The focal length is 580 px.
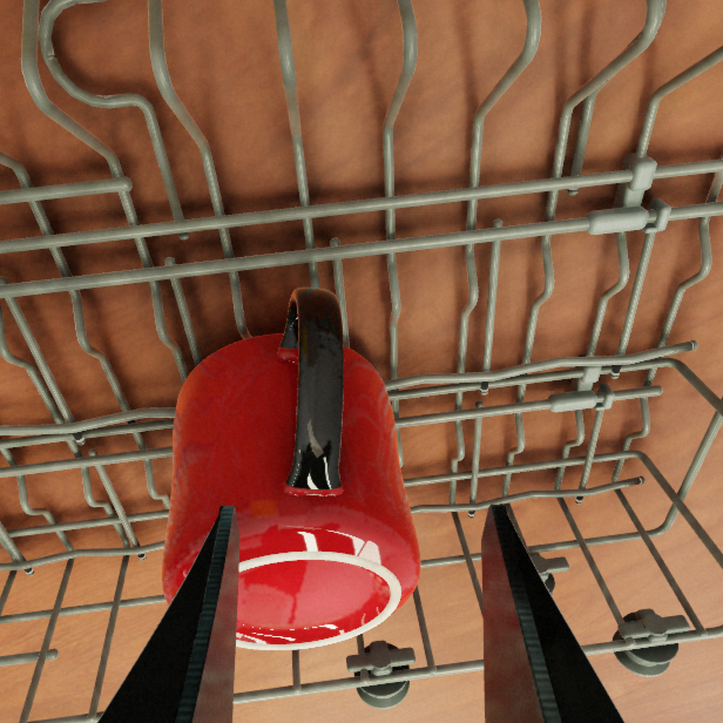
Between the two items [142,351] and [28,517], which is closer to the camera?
[142,351]

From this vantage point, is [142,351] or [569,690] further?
[142,351]

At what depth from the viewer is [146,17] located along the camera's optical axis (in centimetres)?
17.7

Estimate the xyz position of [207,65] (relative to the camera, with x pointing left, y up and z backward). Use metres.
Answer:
(0.046, 0.086, -0.185)

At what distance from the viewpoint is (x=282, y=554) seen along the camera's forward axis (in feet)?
0.517

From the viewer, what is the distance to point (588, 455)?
288 millimetres

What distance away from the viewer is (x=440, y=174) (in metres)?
0.212

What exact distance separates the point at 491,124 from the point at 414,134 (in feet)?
0.084

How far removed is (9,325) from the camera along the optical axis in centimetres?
22.3

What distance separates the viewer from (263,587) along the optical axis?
176 mm

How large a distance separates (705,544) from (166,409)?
0.785 ft

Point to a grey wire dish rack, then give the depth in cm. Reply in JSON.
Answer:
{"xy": [635, 648], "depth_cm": 24.0}

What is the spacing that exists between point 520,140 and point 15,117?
0.526ft

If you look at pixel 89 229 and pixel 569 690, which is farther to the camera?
pixel 89 229

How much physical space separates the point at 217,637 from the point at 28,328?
16.6cm

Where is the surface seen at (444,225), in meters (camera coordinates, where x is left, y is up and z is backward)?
(-0.030, 0.048, -0.223)

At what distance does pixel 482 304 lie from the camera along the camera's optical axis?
0.244m

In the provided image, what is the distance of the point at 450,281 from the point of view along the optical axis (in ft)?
0.774

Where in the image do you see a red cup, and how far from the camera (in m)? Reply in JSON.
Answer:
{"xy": [339, 515], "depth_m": 0.162}
